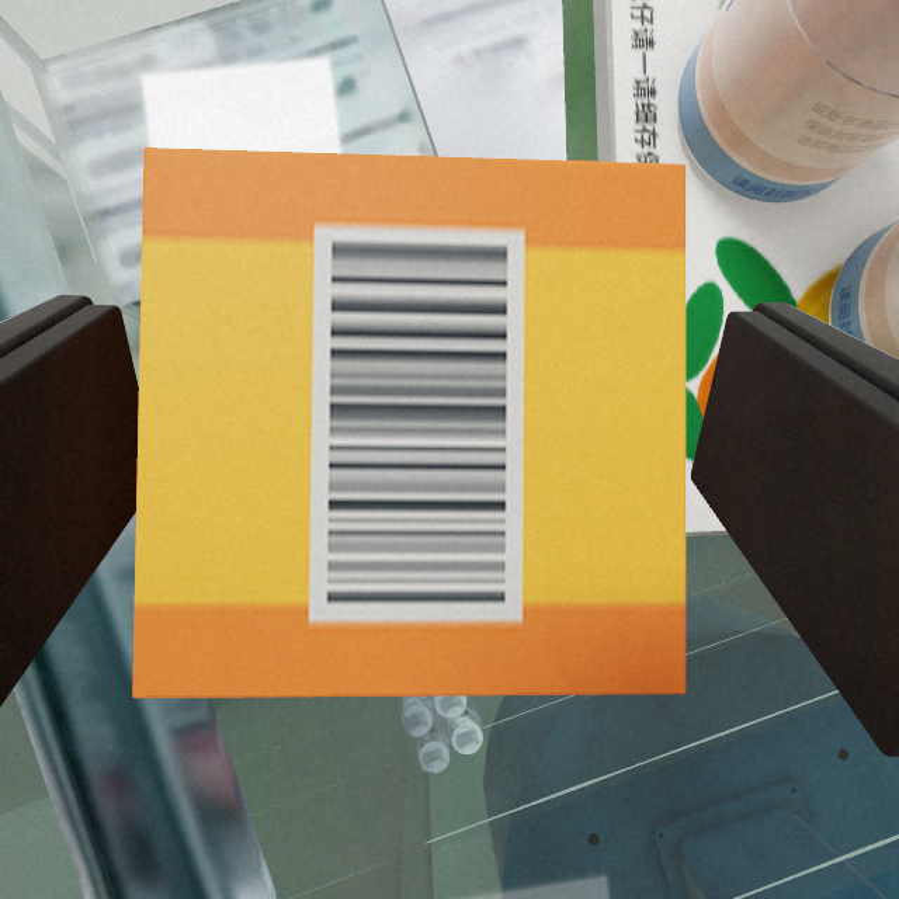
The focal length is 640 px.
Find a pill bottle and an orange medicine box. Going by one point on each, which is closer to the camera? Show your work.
Pill bottle: at (774, 106), depth ≈ 10.7 cm
Orange medicine box: at (503, 339), depth ≈ 5.6 cm
Compare the depths: 5.6 < 10.7
Answer: orange medicine box
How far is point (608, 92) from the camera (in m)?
0.135
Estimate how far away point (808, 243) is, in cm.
13.5
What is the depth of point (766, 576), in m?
0.064
